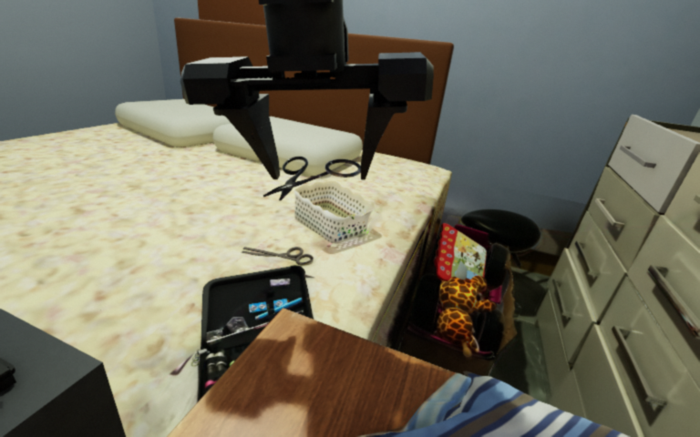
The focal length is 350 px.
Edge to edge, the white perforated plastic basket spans 8.2 inches.
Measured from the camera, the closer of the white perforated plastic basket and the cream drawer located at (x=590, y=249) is the white perforated plastic basket.
